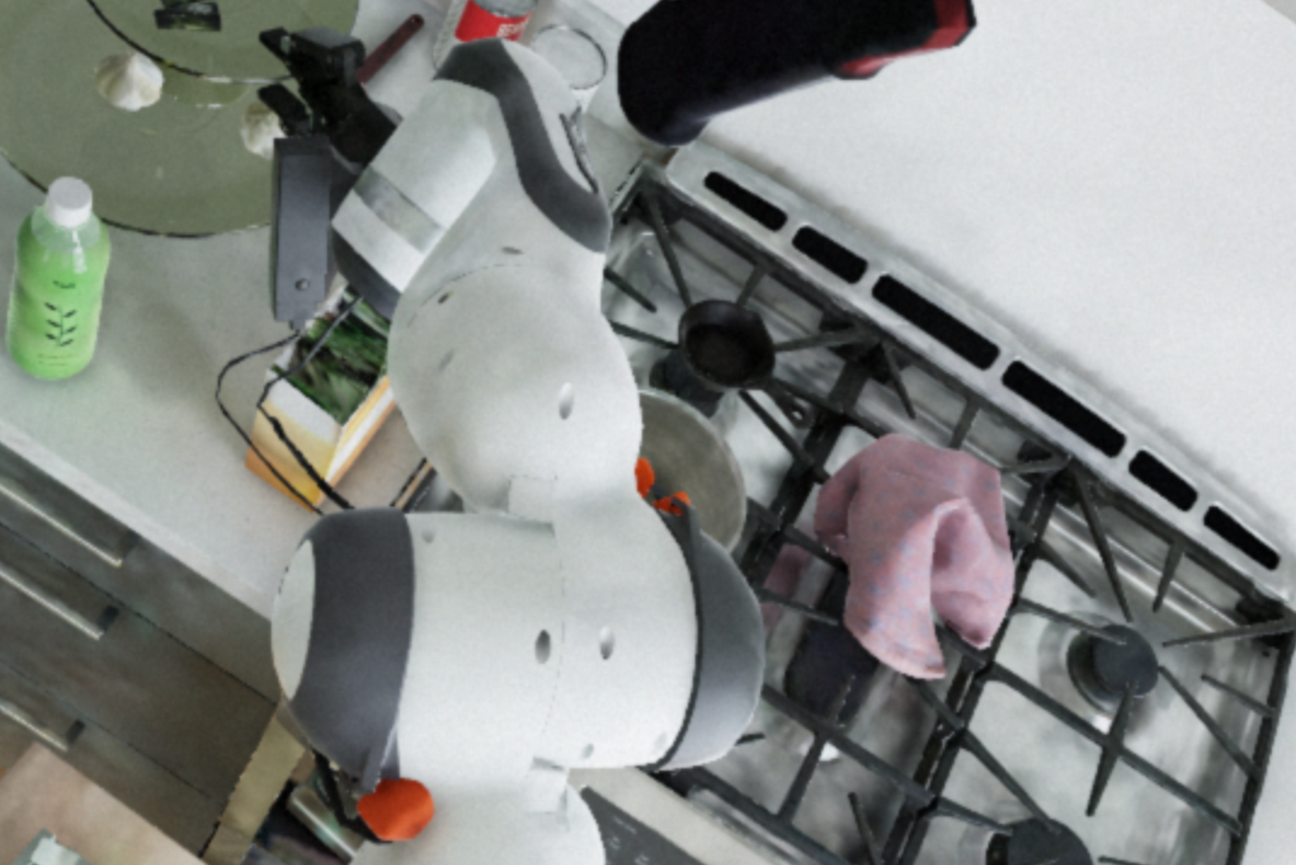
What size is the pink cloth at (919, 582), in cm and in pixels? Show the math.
True size ≈ 22.7 cm
Edges: (896, 434), (934, 678)
Apparent size = √((934 − 896)² + (678 − 434)²) = 247 px
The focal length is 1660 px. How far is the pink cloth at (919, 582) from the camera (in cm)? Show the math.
Depth = focal length × true size / apparent size = 1660 × 22.7 / 247 = 152.6 cm
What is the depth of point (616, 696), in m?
0.700
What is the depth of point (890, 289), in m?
1.579
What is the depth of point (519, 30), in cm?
154.5
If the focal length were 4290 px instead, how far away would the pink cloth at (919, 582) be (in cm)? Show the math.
Depth = focal length × true size / apparent size = 4290 × 22.7 / 247 = 394.3 cm
